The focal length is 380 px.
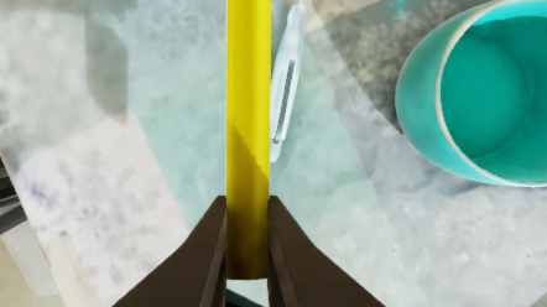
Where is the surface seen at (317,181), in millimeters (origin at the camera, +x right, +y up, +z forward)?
(22, -14, 203)

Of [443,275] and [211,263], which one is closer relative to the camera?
[211,263]

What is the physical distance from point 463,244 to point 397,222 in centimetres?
3.5

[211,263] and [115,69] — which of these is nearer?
[211,263]

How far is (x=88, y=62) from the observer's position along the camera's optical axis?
0.631 ft

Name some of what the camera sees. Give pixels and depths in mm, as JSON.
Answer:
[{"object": "small screwdriver", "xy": [290, 52], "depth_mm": 184}]

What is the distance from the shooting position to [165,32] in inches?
7.59

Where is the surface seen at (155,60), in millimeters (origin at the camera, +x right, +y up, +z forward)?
(-63, 49, 194)

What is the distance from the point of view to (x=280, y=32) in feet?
0.640

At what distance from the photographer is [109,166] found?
0.650ft

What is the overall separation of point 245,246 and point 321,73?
0.381 feet

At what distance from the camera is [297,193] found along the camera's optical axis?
0.667 ft

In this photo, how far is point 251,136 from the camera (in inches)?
4.20

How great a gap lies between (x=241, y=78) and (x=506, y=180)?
11.1 centimetres

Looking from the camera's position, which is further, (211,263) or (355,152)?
(355,152)

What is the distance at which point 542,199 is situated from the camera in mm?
209

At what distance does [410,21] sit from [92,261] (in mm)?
210

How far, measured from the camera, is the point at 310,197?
204 millimetres
